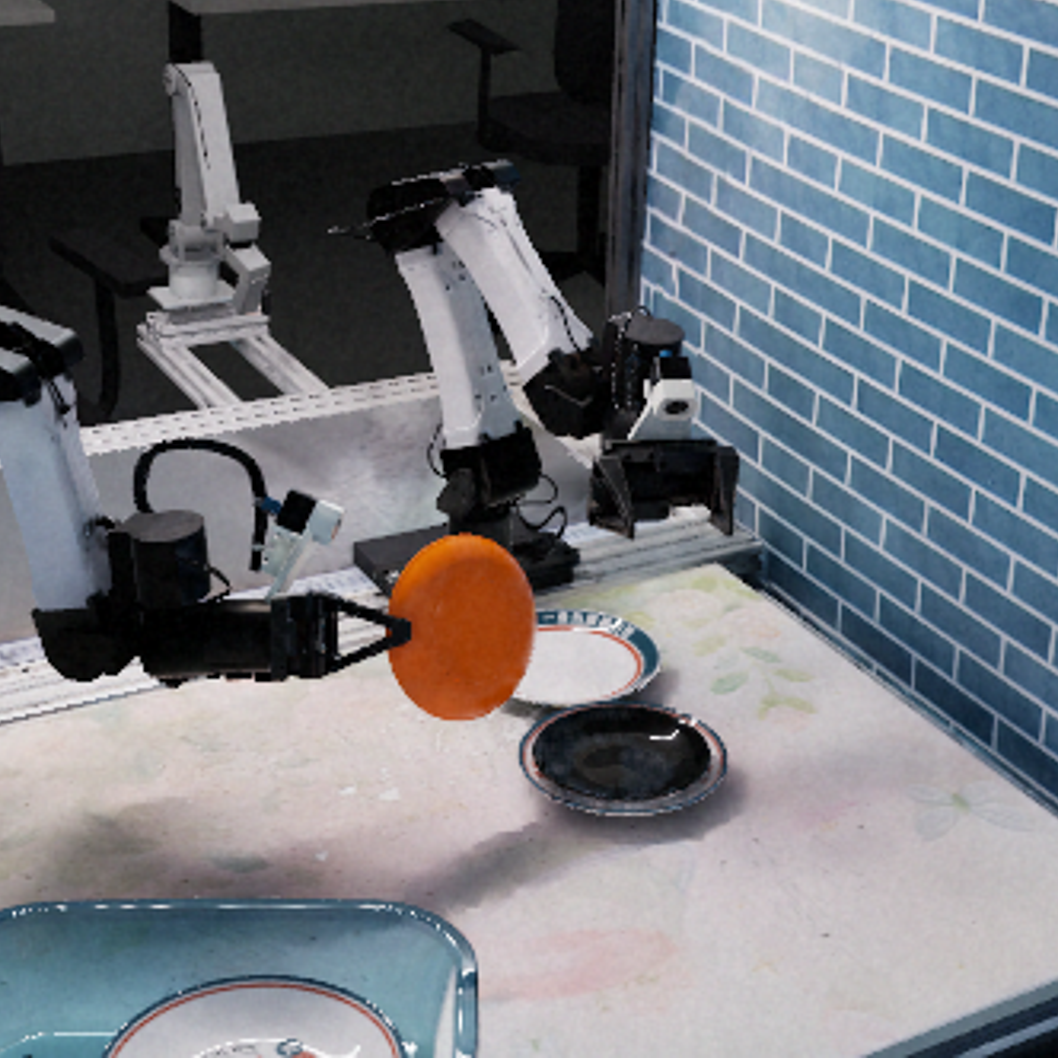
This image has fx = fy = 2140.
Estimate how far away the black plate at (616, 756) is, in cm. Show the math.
Real size ≈ 15.2 cm
Edge pixels: (532, 753), (710, 753)
Apparent size = 710 − 532 = 178 px
Distance = focal length × real size ÷ apparent size = 2140 × 15.2 ÷ 178 = 182.7 cm
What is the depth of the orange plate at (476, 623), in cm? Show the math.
Real size ≈ 14.9 cm
Edge pixels: (460, 535), (460, 719)
Apparent size = 719 − 535 = 184 px
Distance = focal length × real size ÷ apparent size = 2140 × 14.9 ÷ 184 = 173.3 cm
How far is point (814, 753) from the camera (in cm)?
189.1
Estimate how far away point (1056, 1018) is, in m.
1.597
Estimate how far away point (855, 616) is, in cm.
214.4
